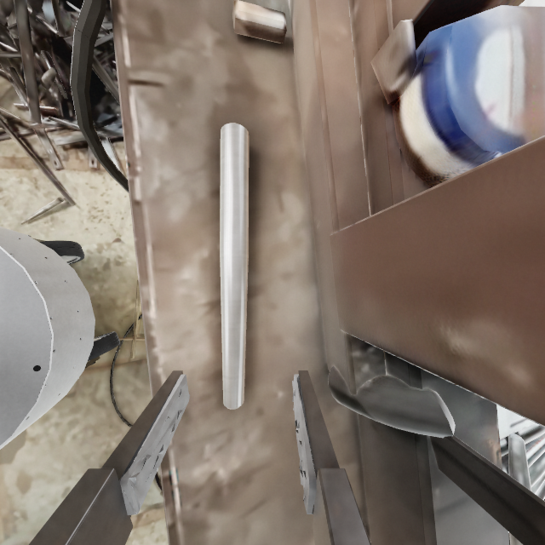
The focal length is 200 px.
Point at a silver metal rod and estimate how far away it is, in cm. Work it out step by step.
Pixel: (235, 398)
Edge pixels: (234, 122), (234, 409)
Span in pixels = 409 - 122 = 287 px
Physical span: about 14.9 cm
Depth = focal length * physical span / span in pixels = 200 * 14.9 / 287 = 10.4 cm
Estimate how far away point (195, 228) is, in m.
0.113
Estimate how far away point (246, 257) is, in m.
0.107
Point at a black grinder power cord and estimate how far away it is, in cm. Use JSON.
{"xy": [85, 32], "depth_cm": 9.8}
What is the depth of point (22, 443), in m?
0.650
